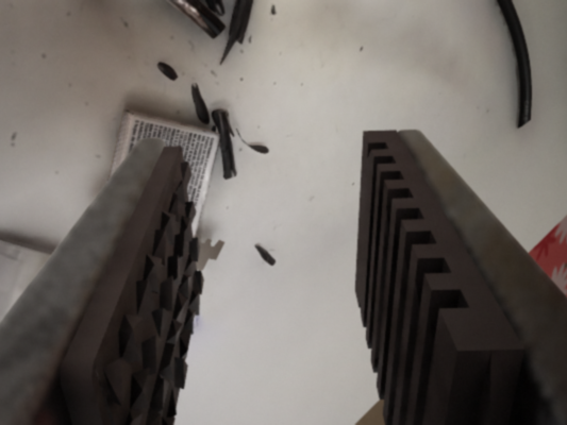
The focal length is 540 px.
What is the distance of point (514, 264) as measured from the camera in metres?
0.04

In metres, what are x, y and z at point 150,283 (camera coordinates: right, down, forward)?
(-0.011, 0.006, 0.046)

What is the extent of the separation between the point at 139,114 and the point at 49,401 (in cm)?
11.9

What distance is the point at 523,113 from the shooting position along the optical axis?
26.1 centimetres

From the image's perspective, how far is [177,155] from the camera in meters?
0.06

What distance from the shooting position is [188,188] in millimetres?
154

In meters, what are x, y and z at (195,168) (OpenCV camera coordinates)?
(-0.025, -0.013, 0.154)

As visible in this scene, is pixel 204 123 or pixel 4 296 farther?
pixel 204 123

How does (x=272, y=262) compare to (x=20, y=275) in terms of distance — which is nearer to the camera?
(x=20, y=275)

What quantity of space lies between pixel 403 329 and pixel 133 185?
29 millimetres

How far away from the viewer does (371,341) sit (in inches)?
2.61

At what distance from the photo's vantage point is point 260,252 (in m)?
0.18

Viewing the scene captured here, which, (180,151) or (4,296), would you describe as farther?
(4,296)

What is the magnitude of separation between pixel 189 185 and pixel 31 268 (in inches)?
1.85

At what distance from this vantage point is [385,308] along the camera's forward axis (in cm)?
5.5

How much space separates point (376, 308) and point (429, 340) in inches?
0.82

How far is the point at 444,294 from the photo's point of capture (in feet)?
0.12
